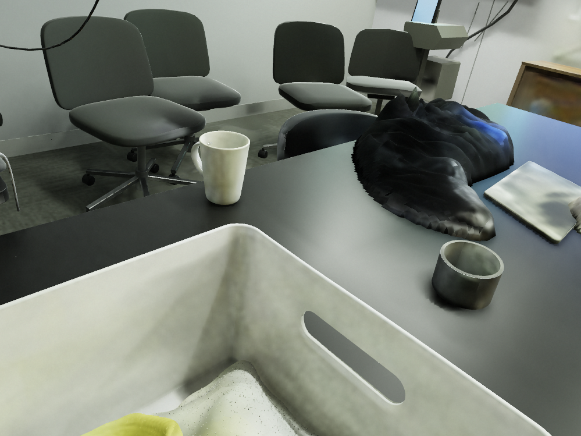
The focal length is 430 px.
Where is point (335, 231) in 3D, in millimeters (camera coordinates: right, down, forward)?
(75, 22, 706)

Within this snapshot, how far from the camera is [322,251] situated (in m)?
0.652

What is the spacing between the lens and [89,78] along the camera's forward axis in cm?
192.8

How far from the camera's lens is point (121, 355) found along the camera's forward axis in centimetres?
35.4

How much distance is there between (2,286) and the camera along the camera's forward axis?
1.691ft

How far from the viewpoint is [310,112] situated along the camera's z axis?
111.5cm

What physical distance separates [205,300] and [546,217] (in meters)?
0.706

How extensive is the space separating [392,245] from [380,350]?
40.0cm

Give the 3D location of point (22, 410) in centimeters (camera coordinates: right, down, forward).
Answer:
(-19.5, 14.0, 31.2)

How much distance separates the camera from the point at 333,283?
0.326 metres

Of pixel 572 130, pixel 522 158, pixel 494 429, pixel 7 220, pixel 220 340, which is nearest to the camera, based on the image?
pixel 494 429

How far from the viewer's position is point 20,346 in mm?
291

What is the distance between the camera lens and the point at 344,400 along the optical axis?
34.2 cm

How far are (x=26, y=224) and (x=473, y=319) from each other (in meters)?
1.885

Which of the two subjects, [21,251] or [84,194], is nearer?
[21,251]

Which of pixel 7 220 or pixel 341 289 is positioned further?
pixel 7 220

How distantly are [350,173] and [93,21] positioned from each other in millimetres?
1602
